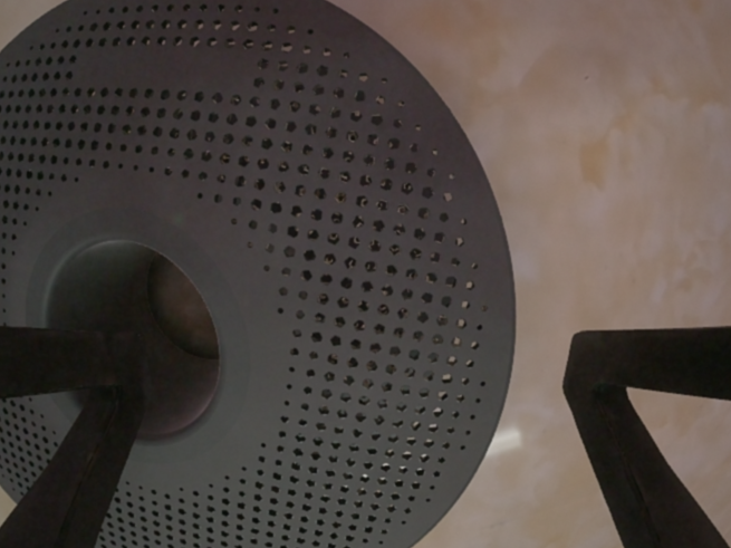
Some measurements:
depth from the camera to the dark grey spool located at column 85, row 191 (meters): 0.093
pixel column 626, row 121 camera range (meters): 0.153
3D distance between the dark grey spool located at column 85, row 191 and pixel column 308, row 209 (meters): 0.059
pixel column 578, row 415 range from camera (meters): 0.081
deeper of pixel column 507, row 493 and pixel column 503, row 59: pixel column 507, row 493
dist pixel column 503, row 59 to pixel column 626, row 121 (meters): 0.059
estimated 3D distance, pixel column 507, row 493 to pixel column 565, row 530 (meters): 0.051
